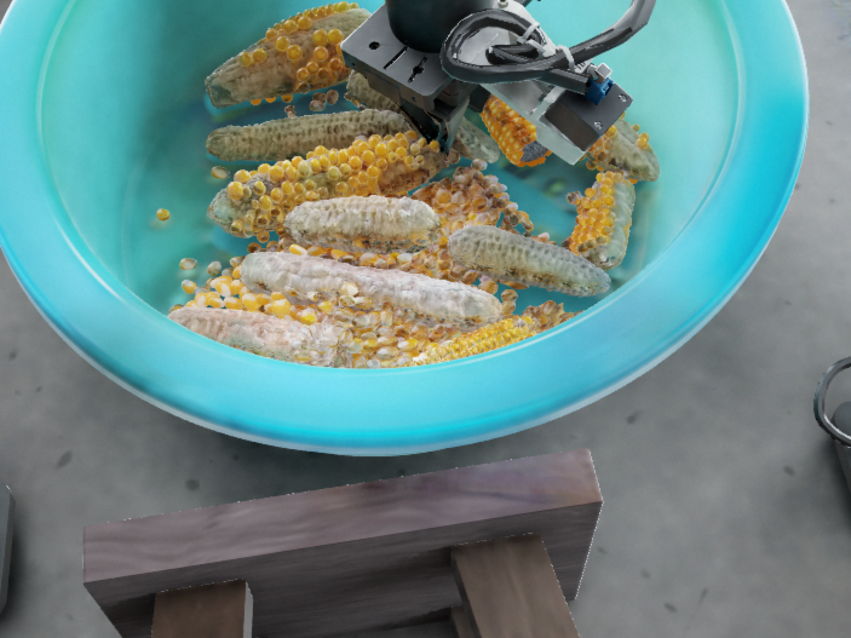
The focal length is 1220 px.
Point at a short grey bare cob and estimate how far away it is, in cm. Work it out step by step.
Location: (557, 271)
Endpoints: (447, 238), (608, 287)
Size in the image = sqrt((608 - 447)^2 + (287 - 238)^2) = 168 px
True size: about 9.2 cm
Depth = focal length * true size / size in the image = 1220 * 9.2 / 168 = 66.8 cm
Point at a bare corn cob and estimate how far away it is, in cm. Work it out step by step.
Location: (371, 235)
Endpoints: (284, 221), (441, 227)
Size in the image = sqrt((441 - 284)^2 + (227 - 221)^2) = 157 px
True size: about 9.0 cm
Depth = focal length * true size / size in the image = 1220 * 9.0 / 157 = 69.9 cm
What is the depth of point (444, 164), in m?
0.750
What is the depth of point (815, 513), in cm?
62.1
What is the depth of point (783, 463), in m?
0.637
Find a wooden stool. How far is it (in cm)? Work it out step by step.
Location: (528, 516)
Endpoints: (82, 558), (586, 558)
Size in the image = 586 - 82 = 504 px
True size: about 22.1 cm
Depth = focal length * true size / size in the image = 1220 * 22.1 / 504 = 53.5 cm
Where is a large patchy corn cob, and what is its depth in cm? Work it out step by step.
Location: (340, 170)
Endpoints: (213, 218), (440, 147)
Size in the image = sqrt((440 - 213)^2 + (218 - 147)^2) = 238 px
True size: about 13.9 cm
Depth = focal length * true size / size in the image = 1220 * 13.9 / 238 = 71.3 cm
